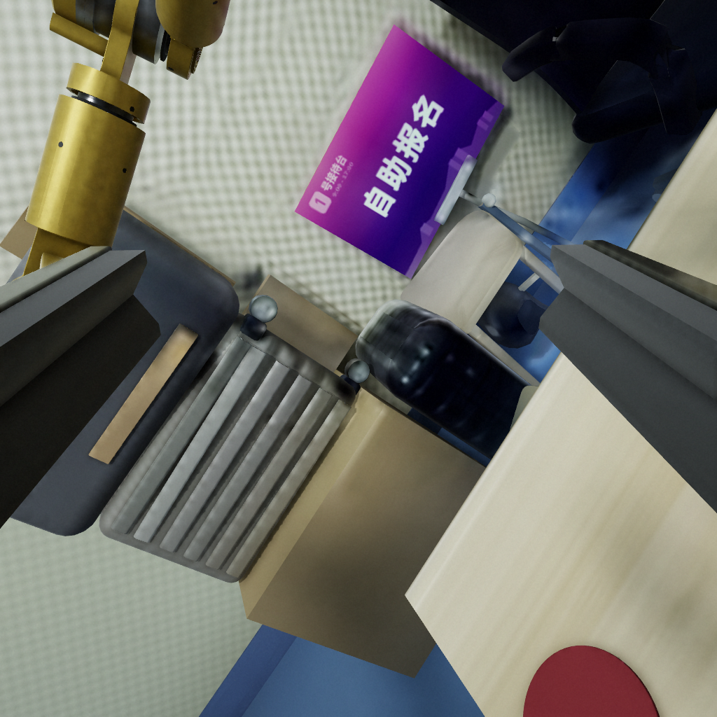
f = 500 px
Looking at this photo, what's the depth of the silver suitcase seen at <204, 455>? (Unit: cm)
Estimated at 112.6 cm.
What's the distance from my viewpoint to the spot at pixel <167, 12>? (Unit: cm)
35.0 cm from the camera.
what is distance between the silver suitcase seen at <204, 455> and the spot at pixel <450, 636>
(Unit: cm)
Around 82.0 cm.
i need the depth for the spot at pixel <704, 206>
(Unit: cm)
About 45.5 cm from the camera.
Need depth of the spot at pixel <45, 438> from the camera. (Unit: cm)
Roughly 7.2 cm.
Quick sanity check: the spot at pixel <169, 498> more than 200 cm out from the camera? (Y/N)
N
